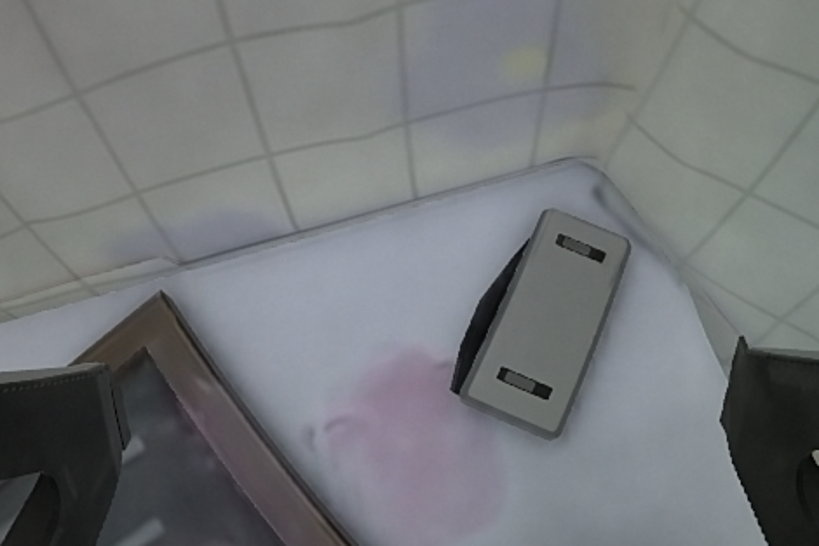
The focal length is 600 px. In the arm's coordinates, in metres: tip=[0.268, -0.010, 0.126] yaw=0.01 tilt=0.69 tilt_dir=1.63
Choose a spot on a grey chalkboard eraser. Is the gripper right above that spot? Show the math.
Grey chalkboard eraser: at (509, 353)
Where the gripper would land: (438, 473)
Error right in the picture ≈ 0.034 m
Error up in the picture ≈ 0.055 m
Picture right, in the arm's axes = (cos(yaw), sin(yaw)) = (cos(0.01), sin(0.01)) = (1.000, 0.010)
Picture up, in the arm's axes = (-sin(yaw), cos(yaw)) = (-0.010, 1.000)
Move = error right * picture right + error up * picture up = 0.034 * (1.000, 0.010) + 0.055 * (-0.010, 1.000) = (0.033, 0.055) m
Target = tip + move = (0.268, -0.010) + (0.033, 0.055) = (0.301, 0.045) m
Length of the move = sqrt(0.033^2 + 0.055^2) = 0.064 m
Lined up (within 0.02 m)? 0.064 >= 0.02, so no
